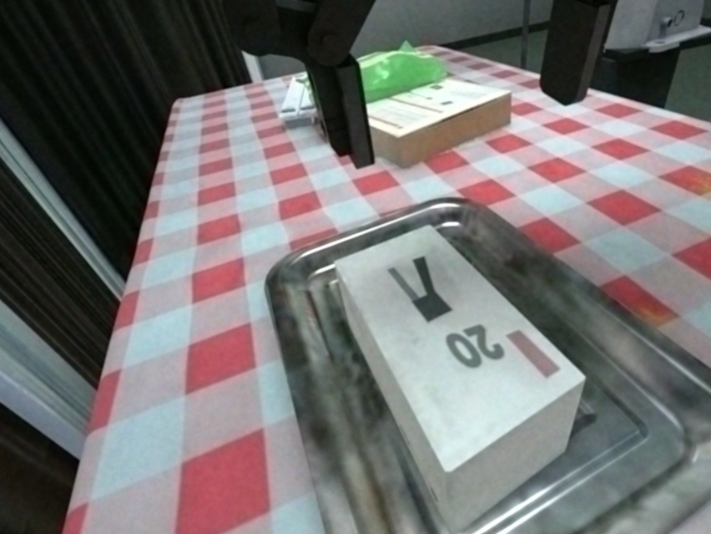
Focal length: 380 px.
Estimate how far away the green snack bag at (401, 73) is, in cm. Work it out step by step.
Physical size ~ 5.6 cm
Edges: (394, 51), (407, 91)
Size in the image = sqrt((407 - 394)**2 + (91 - 51)**2) = 42 px
Distance from the camera = focal length * physical size / size in the image = 380 * 5.6 / 42 = 50.7 cm
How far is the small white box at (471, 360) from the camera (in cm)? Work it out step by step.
Physical size ~ 12.7 cm
Edges: (410, 232), (528, 478)
Size in the image = sqrt((528 - 410)**2 + (478 - 232)**2) = 273 px
Distance from the camera = focal length * physical size / size in the image = 380 * 12.7 / 273 = 17.7 cm
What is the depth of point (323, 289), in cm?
27.2
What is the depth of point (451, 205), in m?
0.317
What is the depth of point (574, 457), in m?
0.165
